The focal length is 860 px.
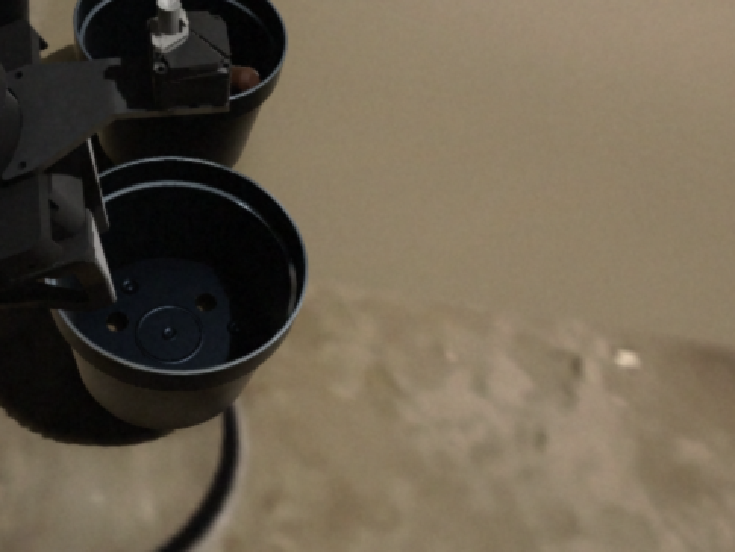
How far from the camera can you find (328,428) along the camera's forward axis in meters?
0.55

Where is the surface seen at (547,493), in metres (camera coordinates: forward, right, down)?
(0.562, 0.115, 0.138)

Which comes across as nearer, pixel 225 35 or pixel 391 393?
pixel 225 35

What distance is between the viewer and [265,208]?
20.31 inches

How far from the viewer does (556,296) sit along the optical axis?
65.5 centimetres

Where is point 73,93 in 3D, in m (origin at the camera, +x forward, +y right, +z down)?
(0.287, -0.100, -0.062)

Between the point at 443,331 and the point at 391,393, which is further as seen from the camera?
the point at 443,331

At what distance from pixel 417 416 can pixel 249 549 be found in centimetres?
14.0

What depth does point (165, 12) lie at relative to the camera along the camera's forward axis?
262mm

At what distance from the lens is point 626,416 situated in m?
0.61

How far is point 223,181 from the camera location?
517mm

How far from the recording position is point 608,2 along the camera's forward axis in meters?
0.89

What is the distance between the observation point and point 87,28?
57.4 cm

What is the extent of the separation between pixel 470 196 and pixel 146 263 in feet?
0.88

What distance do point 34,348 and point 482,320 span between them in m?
0.30

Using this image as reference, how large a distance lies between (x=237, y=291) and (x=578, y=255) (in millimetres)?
279

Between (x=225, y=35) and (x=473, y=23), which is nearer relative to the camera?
(x=225, y=35)

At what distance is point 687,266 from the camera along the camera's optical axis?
70.6 centimetres

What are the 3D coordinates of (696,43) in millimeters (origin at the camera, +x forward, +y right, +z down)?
(888, 338, -240)

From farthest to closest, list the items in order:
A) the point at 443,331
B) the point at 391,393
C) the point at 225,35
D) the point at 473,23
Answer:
the point at 473,23, the point at 443,331, the point at 391,393, the point at 225,35

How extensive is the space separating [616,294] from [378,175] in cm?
20.5

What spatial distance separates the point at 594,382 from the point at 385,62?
329 millimetres

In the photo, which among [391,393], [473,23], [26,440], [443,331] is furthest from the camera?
[473,23]
